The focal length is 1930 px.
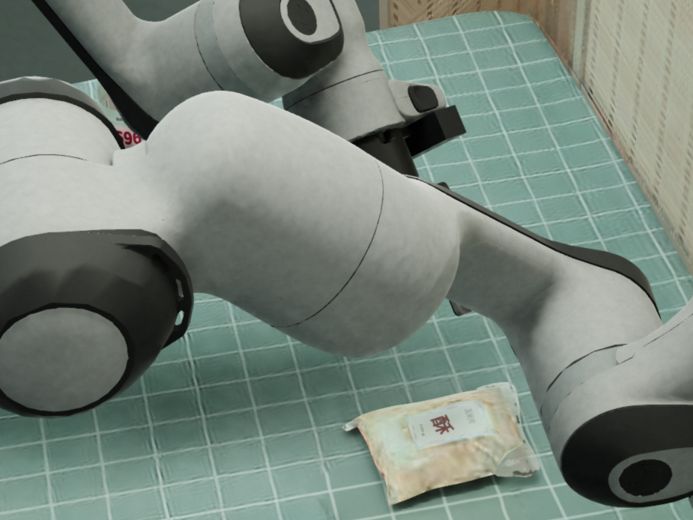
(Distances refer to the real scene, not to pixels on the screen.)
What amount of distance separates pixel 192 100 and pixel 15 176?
103mm

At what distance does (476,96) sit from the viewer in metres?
2.099

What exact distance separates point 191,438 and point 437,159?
460mm

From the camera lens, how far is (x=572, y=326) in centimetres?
121.4

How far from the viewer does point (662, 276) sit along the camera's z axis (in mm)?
1863

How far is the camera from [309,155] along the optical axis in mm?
1015

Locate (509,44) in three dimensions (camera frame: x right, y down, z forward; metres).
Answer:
(0.184, -0.243, 2.172)

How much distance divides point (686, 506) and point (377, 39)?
76.1 centimetres

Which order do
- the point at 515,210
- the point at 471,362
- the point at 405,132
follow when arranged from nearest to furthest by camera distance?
1. the point at 405,132
2. the point at 471,362
3. the point at 515,210

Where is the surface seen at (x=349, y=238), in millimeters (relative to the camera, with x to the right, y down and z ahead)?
(2, -11, 1021)

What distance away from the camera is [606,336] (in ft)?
3.930

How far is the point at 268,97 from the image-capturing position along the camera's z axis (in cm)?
149.4

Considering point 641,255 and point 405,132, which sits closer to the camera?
point 405,132

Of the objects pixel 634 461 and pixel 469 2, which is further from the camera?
pixel 469 2

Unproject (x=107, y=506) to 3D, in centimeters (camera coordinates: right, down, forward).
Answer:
(-20.5, 21.1, 166.0)

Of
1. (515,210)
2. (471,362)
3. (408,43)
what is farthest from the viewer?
(408,43)

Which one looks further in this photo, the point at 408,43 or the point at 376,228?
the point at 408,43

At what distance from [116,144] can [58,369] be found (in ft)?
0.543

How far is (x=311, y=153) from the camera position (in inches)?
40.03

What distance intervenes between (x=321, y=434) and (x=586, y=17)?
2.050 ft

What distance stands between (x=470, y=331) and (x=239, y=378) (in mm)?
222

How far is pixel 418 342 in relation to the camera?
180.4 centimetres

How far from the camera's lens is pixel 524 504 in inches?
64.81
